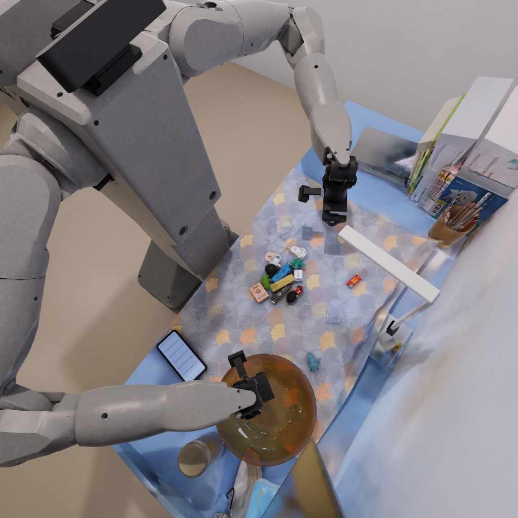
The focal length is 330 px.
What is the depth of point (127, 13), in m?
0.395
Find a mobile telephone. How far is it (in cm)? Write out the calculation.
Pixel: (180, 358)
Edges: (164, 337), (198, 377)
Apparent size = √((198 - 164)² + (377 - 337)²) = 52 px
True size ≈ 16.5 cm
Depth = focal length × true size / apparent size = 330 × 16.5 / 52 = 104.7 cm
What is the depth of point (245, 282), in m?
1.070
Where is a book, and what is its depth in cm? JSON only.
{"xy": [430, 190], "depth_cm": 100.7}
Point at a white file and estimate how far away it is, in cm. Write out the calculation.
Pixel: (487, 95)
Edges: (444, 127), (471, 145)
Apparent size = √((471 - 444)² + (145 - 127)²) = 32 px
True size ≈ 8.1 cm
Depth = focal length × true size / apparent size = 330 × 8.1 / 32 = 83.5 cm
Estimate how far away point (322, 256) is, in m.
1.074
